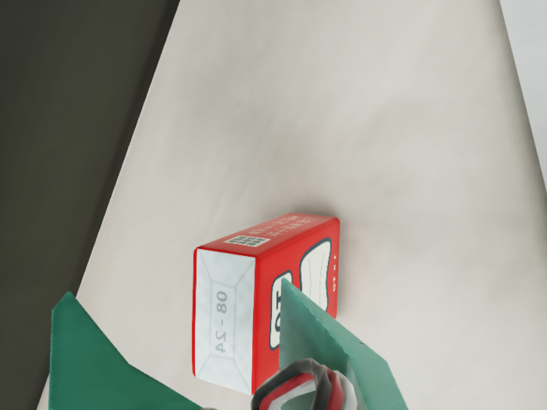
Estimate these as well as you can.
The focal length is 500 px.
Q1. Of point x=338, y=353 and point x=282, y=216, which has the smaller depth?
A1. point x=338, y=353

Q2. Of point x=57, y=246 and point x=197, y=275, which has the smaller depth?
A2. point x=197, y=275

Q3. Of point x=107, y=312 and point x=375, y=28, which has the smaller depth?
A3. point x=375, y=28

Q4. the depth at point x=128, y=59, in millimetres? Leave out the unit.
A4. 248

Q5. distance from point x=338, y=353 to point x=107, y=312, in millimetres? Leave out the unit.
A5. 238

